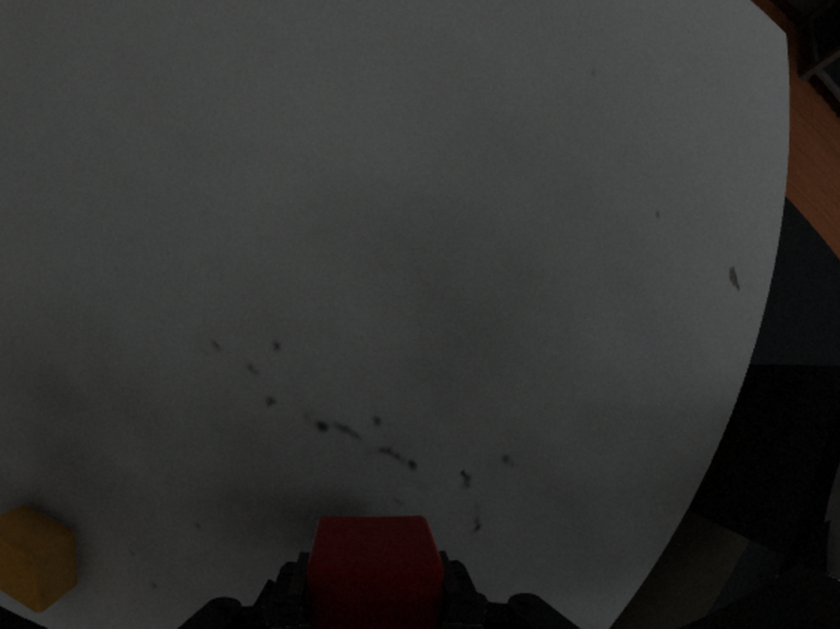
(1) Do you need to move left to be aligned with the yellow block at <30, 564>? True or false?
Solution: True.
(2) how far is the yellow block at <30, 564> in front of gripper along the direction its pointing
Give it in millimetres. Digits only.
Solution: 5
